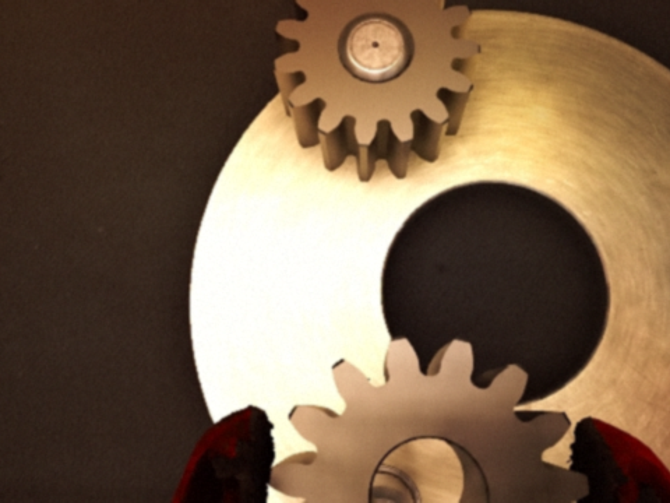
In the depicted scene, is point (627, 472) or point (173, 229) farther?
point (173, 229)

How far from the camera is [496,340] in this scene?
0.568ft

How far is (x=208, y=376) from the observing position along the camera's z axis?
6.55 inches

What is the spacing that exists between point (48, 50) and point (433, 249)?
0.108 meters

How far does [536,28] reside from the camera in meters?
0.179

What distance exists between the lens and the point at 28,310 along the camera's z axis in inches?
7.05

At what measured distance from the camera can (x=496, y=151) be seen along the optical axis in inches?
6.83

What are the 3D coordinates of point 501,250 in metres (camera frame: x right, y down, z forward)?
(0.040, 0.000, 0.177)

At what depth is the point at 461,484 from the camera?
6.28 inches

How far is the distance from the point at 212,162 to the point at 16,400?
0.071m

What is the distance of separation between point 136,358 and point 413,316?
0.065m

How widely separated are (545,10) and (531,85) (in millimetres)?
26

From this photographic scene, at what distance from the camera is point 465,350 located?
3.94 inches

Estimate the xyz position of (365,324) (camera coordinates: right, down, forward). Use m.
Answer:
(0.007, 0.016, 0.167)

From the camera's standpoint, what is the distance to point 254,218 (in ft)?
0.567

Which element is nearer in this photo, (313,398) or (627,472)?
(627,472)

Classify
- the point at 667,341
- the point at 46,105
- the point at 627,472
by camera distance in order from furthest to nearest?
the point at 46,105, the point at 667,341, the point at 627,472

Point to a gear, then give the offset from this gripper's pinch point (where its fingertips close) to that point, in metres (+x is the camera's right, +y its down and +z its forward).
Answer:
(511, 461), offset (0.010, -0.002, -0.014)
